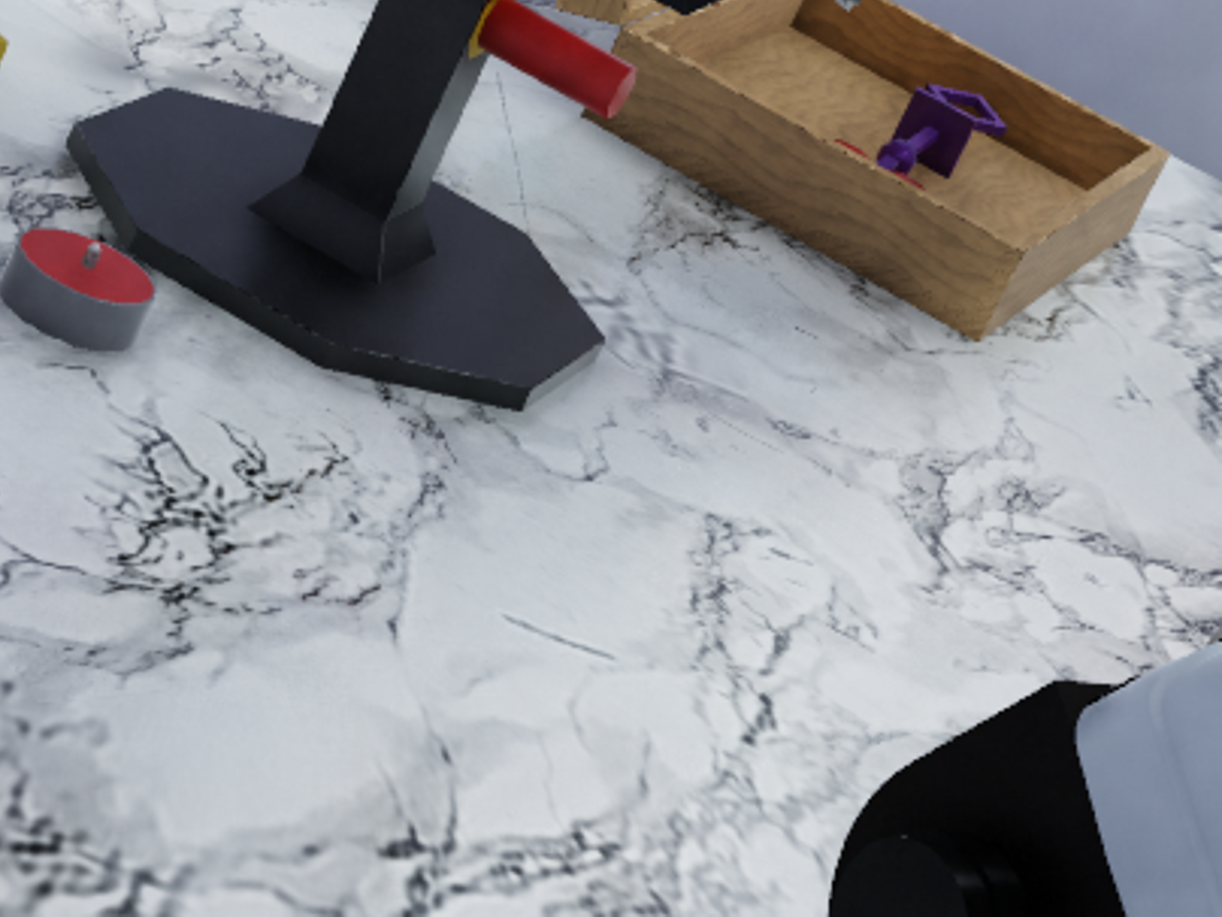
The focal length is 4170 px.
How wide is the tea light at (77, 289) where the fingers would close on it?

Approx. 3.8 centimeters

From where this photo was taken, how far away is the pedestal at (331, 282)?

Approx. 113.2 centimeters

Estimate how far from the lens the tea light at (77, 289) is.

Approx. 104.4 centimeters

